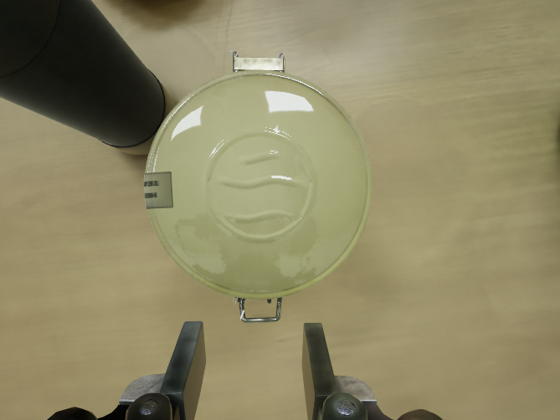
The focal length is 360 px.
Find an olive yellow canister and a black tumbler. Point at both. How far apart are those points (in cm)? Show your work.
Olive yellow canister: at (267, 203), depth ≈ 14.0 cm
Black tumbler: at (78, 76), depth ≈ 15.8 cm
Difference across the image ≈ 10.2 cm
Depth difference = 15.8 − 14.0 = 1.8 cm
Distance = √(difference across the image² + depth difference²) = √(10.2² + 1.8²) = 10.4 cm
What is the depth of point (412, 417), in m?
0.09
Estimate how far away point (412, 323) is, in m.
0.32
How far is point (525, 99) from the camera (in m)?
0.31
